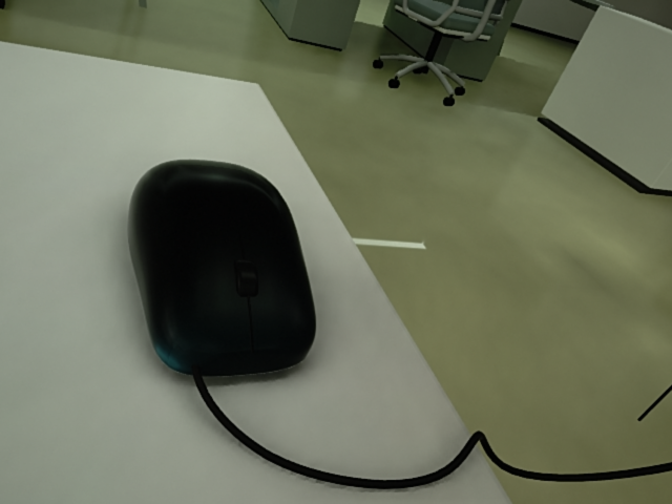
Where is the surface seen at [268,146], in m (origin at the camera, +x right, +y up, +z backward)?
(-0.041, 0.064, -0.318)

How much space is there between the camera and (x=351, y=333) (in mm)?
206

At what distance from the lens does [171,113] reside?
31.5cm

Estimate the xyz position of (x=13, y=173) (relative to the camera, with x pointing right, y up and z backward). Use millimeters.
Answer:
(-138, 33, -221)

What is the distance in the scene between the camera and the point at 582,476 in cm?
18.8

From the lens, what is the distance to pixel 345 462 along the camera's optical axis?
6.24 inches

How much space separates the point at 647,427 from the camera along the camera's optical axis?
139.2cm

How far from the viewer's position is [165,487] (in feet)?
0.44

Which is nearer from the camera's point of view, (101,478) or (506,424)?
(101,478)

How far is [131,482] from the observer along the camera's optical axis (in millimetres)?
134

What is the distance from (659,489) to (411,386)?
1.34 metres

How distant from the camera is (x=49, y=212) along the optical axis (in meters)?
0.21

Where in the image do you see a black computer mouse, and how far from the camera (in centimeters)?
(247, 245), 17.8 centimeters

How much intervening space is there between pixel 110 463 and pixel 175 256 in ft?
0.21

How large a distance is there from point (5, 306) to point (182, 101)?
0.20 m

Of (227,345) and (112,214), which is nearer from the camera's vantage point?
(227,345)

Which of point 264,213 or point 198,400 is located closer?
point 198,400

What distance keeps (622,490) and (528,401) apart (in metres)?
0.26
